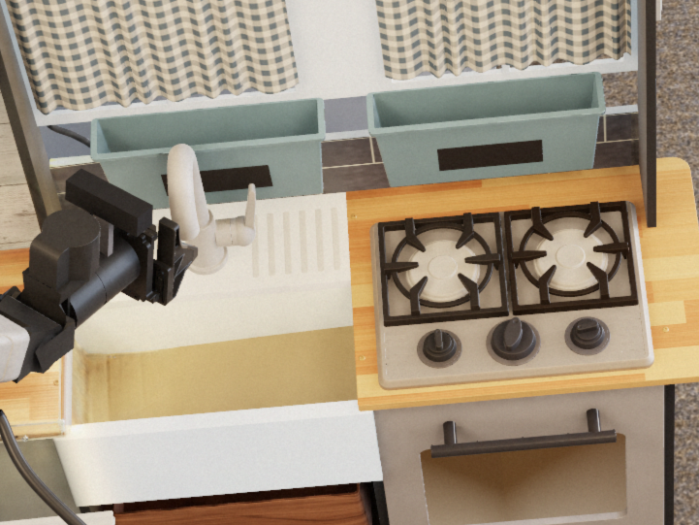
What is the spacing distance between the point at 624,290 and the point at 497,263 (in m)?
0.14

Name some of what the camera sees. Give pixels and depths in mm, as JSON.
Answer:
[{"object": "tap spout", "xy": [187, 208], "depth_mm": 2945}, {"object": "knob", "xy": [509, 344], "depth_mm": 3016}, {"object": "tap lever", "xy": [245, 230], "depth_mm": 3106}]

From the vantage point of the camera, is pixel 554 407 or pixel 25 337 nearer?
pixel 25 337

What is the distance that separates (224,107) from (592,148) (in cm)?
40.4

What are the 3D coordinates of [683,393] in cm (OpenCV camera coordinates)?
(42.8, 16.8, 362.3)

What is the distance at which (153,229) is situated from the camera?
297.6cm

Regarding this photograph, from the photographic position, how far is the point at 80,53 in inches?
115.77

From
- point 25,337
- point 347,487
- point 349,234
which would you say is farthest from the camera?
point 347,487

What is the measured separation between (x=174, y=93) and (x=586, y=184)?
1.612 ft

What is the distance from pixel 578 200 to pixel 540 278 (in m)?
0.14

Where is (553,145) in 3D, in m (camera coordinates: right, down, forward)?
(0.221, -0.127, 3.067)

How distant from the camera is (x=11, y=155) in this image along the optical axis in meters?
3.05

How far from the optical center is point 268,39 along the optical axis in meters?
2.93

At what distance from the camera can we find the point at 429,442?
3.11 meters

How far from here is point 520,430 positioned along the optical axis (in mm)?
3095

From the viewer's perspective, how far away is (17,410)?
3065 mm

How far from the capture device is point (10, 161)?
305.6 centimetres

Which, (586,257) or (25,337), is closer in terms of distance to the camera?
(25,337)
